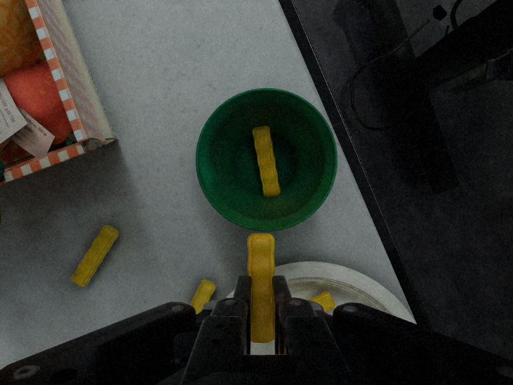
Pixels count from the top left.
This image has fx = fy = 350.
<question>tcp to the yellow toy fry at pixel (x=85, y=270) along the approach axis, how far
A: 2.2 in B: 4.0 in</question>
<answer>B: 4.0 in</answer>
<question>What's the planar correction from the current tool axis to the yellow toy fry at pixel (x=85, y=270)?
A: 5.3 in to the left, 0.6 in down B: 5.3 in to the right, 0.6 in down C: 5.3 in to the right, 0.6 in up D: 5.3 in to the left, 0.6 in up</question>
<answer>A: 5.3 in to the left, 0.6 in down</answer>
